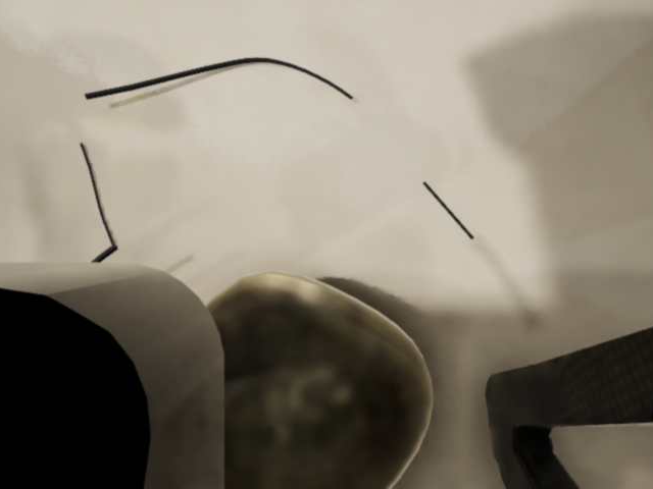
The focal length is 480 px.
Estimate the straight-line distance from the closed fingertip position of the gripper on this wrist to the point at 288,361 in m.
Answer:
0.02

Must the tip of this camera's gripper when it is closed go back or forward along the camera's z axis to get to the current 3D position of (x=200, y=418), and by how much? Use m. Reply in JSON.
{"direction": "back", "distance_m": 0.080}

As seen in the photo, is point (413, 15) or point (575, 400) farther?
point (413, 15)

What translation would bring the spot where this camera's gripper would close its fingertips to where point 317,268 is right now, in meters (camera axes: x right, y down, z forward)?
(0.008, -0.029, 0.024)

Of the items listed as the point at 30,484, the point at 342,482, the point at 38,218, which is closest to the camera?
the point at 30,484

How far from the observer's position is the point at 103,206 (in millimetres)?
127

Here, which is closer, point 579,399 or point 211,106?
point 579,399

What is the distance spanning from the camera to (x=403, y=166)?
12.9 cm

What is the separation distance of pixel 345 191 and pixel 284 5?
0.06 meters

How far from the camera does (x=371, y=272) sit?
12.5 cm

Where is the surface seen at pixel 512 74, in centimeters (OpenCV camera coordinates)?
(5.2, -4.7, 13.3)

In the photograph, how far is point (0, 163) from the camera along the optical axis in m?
0.13

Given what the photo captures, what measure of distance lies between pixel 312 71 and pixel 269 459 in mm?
99

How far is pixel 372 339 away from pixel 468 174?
5.9 centimetres

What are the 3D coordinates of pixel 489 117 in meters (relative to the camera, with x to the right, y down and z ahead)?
(0.045, -0.035, 0.132)

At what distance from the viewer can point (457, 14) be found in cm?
13.6

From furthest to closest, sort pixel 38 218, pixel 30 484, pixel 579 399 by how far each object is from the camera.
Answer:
pixel 38 218, pixel 579 399, pixel 30 484

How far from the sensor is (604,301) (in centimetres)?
12.5

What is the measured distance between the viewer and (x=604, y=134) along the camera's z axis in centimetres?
13.1

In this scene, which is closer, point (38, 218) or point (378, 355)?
point (378, 355)

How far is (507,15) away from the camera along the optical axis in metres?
0.14

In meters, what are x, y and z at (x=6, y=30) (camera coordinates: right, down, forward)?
(-0.090, -0.061, 0.134)

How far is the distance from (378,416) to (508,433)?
0.03 metres

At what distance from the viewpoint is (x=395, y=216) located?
128mm

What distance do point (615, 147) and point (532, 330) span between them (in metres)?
0.06

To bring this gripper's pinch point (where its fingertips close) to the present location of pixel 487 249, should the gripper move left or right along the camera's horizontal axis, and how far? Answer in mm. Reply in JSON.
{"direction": "right", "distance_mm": 52}
